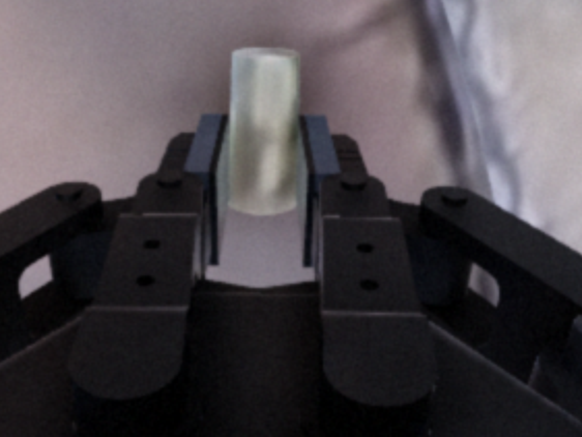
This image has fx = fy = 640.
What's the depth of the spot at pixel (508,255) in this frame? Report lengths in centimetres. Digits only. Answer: 9.8
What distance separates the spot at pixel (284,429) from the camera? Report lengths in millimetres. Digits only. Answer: 68
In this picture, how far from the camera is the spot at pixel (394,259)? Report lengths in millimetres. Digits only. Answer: 87
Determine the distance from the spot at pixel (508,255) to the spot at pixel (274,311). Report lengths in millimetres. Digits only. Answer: 39
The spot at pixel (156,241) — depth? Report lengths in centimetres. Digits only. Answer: 9.0
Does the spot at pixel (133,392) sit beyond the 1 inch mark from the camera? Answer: Yep
